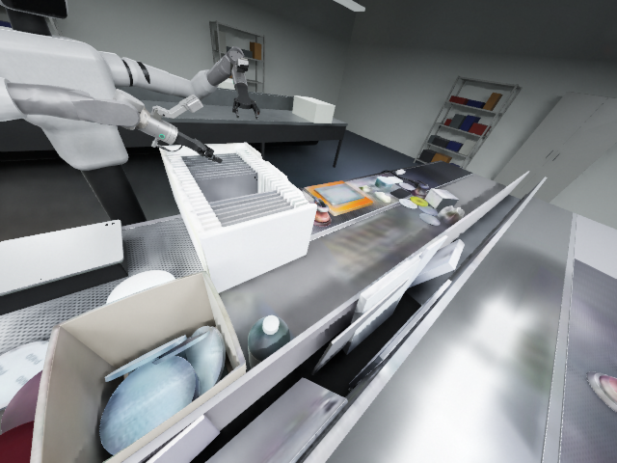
**Report the depth value at the point at (180, 394). [cm] Round it.**
32

**Report the depth value at the white slotted rack at (281, 240). [cm] Round it.**
62

**Report the depth value at the white box at (443, 200). [cm] Round it.**
129

**Report the depth value at the point at (4, 255). [cm] Round it.**
50

**Report the depth value at the point at (386, 264). [cm] Round it.**
83

**Report the depth value at the point at (90, 424). [cm] Round it.**
28

**Give me the range from the camera to the point at (13, 94). [cm] Round it.**
39

